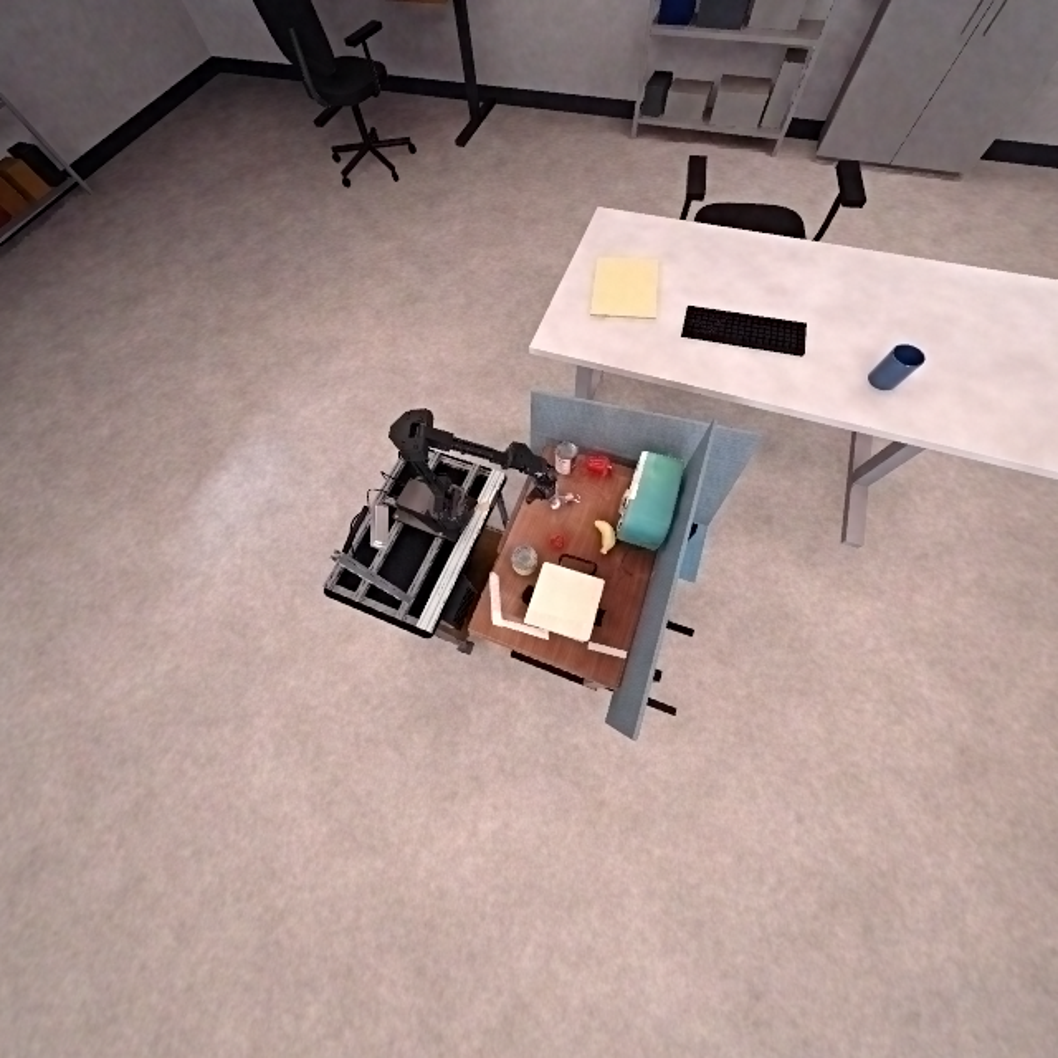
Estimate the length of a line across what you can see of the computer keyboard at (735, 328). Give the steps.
Actual span ≈ 35.6 cm
Endpoints: (684, 320), (804, 339)
Span in the image = √((804 - 684)² + (339 - 320)²) = 121 px
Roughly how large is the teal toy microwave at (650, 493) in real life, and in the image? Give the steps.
Actual span ≈ 23.1 cm
Endpoints: (637, 545), (660, 455)
Span in the image = √((660 - 637)² + (545 - 455)²) = 93 px
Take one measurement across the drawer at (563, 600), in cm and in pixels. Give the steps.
Actual span ≈ 20.9 cm
Endpoints: (526, 589), (604, 614)
Span in the image = √((604 - 526)² + (614 - 589)²) = 82 px
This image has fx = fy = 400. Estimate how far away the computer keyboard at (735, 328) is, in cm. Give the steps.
Distance from the camera = focal length × actual span / span in the image = 400 × 35.6 / 121 = 117.7 cm
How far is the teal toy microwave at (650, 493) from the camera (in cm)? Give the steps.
Distance from the camera = focal length × actual span / span in the image = 400 × 23.1 / 93 = 99.4 cm
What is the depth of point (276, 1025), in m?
1.231
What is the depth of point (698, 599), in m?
1.645
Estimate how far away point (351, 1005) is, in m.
1.237
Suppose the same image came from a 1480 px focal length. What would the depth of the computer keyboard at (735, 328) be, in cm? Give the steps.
Distance from the camera = focal length × actual span / span in the image = 1480 × 35.6 / 121 = 435.4 cm
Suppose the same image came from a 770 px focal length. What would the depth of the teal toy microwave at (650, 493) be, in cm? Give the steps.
Distance from the camera = focal length × actual span / span in the image = 770 × 23.1 / 93 = 191.3 cm
